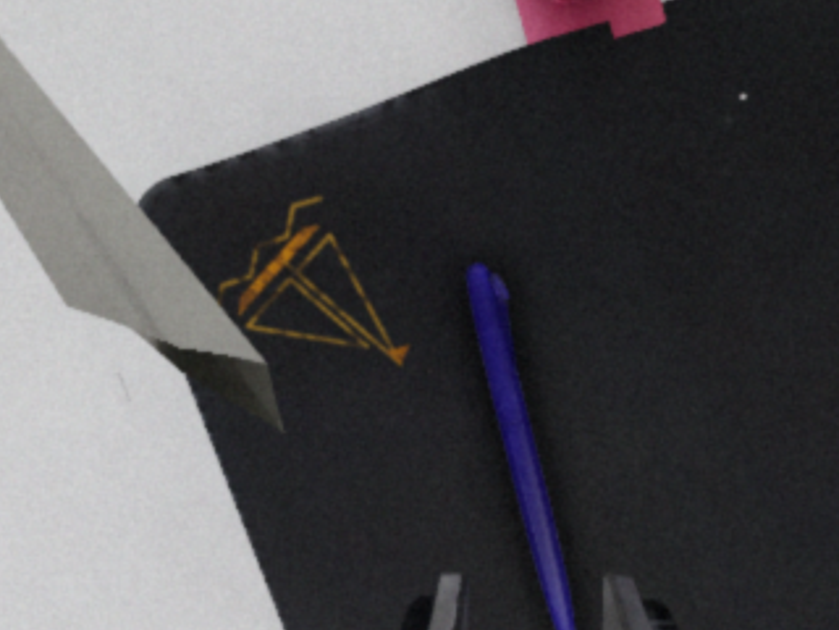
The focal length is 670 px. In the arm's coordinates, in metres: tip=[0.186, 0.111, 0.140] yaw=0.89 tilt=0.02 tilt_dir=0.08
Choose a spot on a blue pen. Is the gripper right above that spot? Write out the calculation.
Blue pen: at (488, 295)
Where the gripper would land: (527, 512)
Offset right in the picture ≈ -0.013 m
Offset up in the picture ≈ 0.072 m
Picture right, in the arm's axes = (cos(yaw), sin(yaw)) = (cos(0.89), sin(0.89)) = (0.629, 0.777)
Picture up, in the arm's axes = (-sin(yaw), cos(yaw)) = (-0.777, 0.629)
Move = offset right * picture right + offset up * picture up = -0.013 * (0.629, 0.777) + 0.072 * (-0.777, 0.629) = (-0.064, 0.035) m
New position = tip + move = (0.186, 0.111) + (-0.064, 0.035) = (0.122, 0.146) m
Length of the move = sqrt((-0.064)^2 + 0.035^2) = 0.073 m
Lined up (within 0.02 m)? 0.073 >= 0.02, so no
